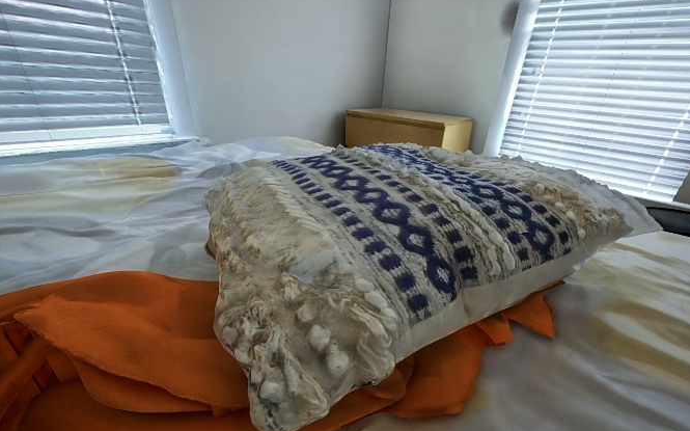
[request] How much further away from here is point (664, 295) than point (55, 366)? (in millimetres)
[reply] In this image, point (664, 295) is behind point (55, 366) by roughly 140 millimeters.
[request] How much further away from here is point (236, 54) than point (4, 331)? (in millimetres)
[reply] In this image, point (236, 54) is behind point (4, 331) by roughly 1434 millimeters.
[request] How much further away from here is point (633, 256) than point (636, 384)? (in millimetres)
[reply] In this image, point (633, 256) is behind point (636, 384) by roughly 178 millimeters.
[request] How far into the scene is point (356, 167), counting from the camera? (in millimetres)
[reply] Point (356, 167) appears at a camera distance of 398 millimeters.
[request] How far is point (664, 295) away from point (636, 384)? (in millimetres)
[reply] The real-world distance between point (664, 295) and point (636, 384) is approximately 180 millimeters.
[request] Estimate, in the real 3D scene, the distance from point (356, 167) to point (633, 256). (in millimetres)
[reply] The distance separating point (356, 167) and point (633, 256) is roughly 478 millimeters.
